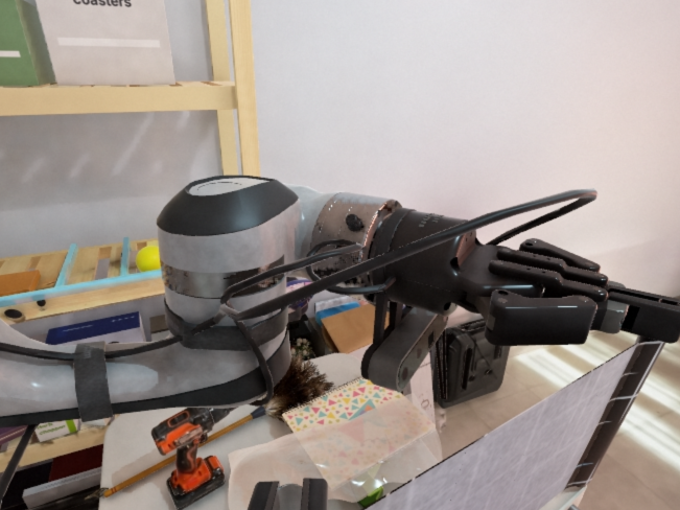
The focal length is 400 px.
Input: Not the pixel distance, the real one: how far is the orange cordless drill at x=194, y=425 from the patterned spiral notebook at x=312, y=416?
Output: About 0.305 meters.
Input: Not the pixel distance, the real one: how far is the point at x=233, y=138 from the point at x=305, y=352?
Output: About 0.812 meters.
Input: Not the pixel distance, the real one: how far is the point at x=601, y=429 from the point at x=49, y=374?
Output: About 0.374 meters.
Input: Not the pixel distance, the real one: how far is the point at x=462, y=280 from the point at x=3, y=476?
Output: About 0.296 meters.
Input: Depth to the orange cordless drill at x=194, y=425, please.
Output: Close to 0.784 meters.
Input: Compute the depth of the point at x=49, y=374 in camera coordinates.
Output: Estimated at 0.256 meters.
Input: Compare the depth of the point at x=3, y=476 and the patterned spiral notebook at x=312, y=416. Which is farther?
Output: The patterned spiral notebook at x=312, y=416 is farther.
